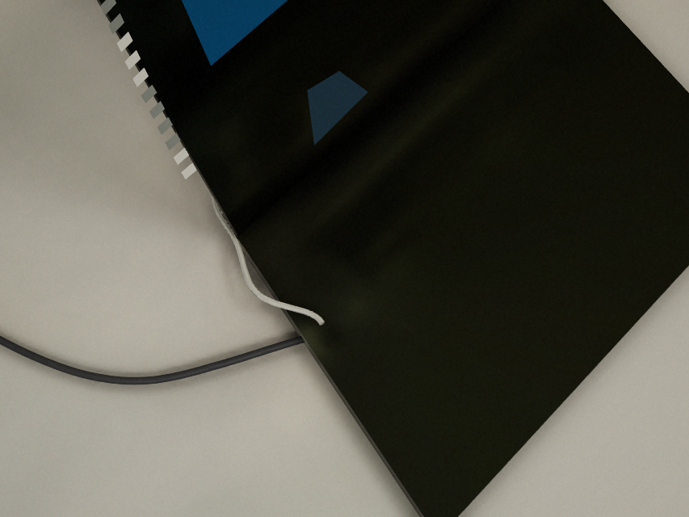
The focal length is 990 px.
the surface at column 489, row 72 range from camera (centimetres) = 72.5
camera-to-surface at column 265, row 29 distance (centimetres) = 61.1
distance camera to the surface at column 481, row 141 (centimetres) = 70.2
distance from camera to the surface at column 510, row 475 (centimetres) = 62.8
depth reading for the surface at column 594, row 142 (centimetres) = 70.2
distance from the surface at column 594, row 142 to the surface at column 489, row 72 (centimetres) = 9.2
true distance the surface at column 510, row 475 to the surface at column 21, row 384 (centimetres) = 32.4
